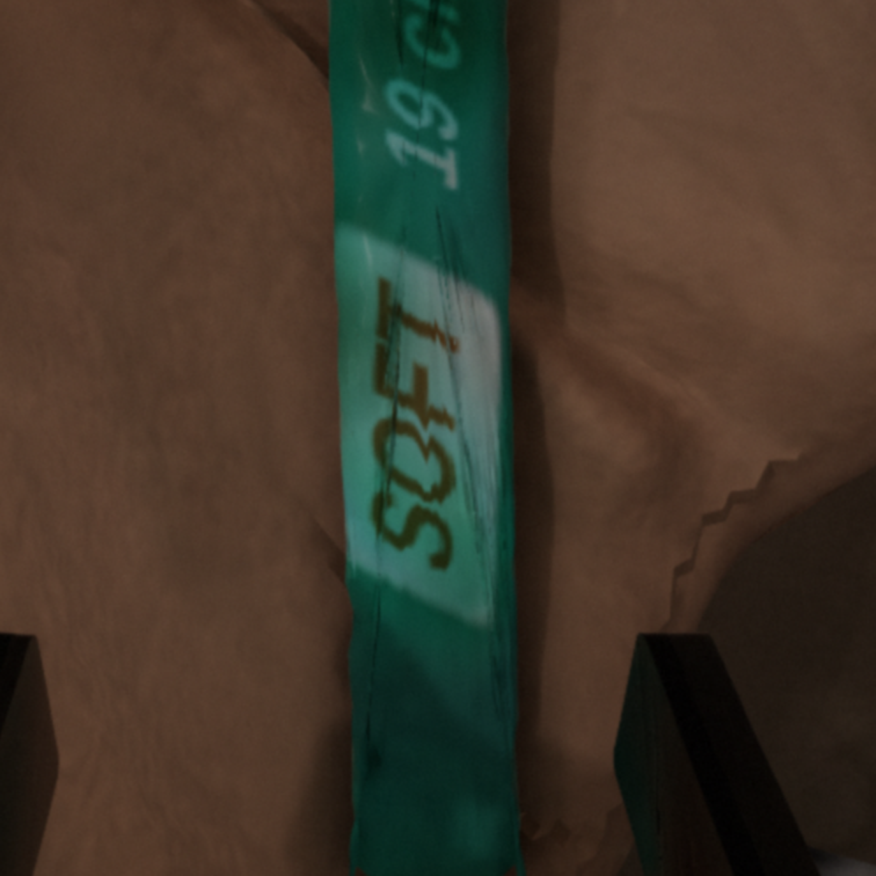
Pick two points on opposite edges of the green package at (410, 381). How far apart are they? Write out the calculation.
Physical span ~ 2.8 cm
Edge pixels: (339, 384), (511, 379)
Span in the image = sqrt((511 - 339)**2 + (384 - 379)**2) = 172 px
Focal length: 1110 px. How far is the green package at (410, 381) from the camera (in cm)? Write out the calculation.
Distance from the camera = focal length * physical span / span in the image = 1110 * 2.8 / 172 = 18.1 cm
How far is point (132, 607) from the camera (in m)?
0.202
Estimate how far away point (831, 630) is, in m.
0.968
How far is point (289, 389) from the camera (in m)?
0.214
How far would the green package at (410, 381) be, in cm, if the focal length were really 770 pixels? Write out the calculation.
Distance from the camera = focal length * physical span / span in the image = 770 * 2.8 / 172 = 12.5 cm
